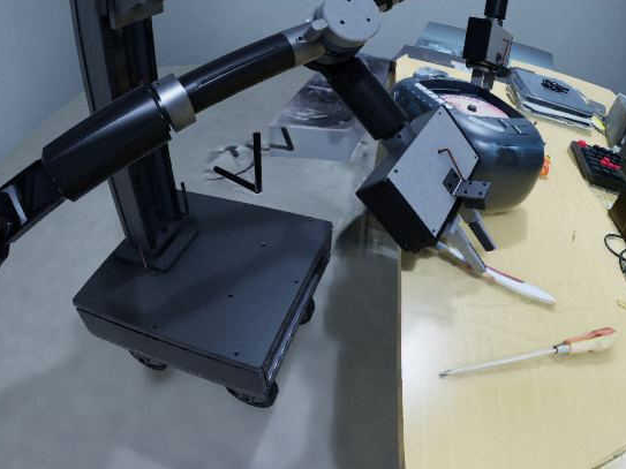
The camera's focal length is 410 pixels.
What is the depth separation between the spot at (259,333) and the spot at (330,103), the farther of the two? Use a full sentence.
Relative to the spot at (259,333), the spot at (330,103) is further back by 1372 mm.
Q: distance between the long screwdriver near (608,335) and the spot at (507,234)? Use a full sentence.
The distance of the long screwdriver near (608,335) from the spot at (507,234) is about 209 mm.
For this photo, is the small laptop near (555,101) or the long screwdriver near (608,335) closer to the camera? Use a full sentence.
Comparing the small laptop near (555,101) with the long screwdriver near (608,335), the nearer to the camera is the long screwdriver.
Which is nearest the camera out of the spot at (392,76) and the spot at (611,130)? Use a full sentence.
Looking at the spot at (392,76) and the spot at (611,130), what sits nearer the lens is the spot at (611,130).
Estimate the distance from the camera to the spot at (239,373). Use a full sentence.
The range from the camera to the spot at (239,373) is 833 mm.
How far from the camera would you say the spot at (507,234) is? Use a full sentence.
From the viewpoint of this photo, the spot at (507,234) is 538 mm away.
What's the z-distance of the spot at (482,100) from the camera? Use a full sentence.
The camera sees the spot at (482,100) at a depth of 634 mm.
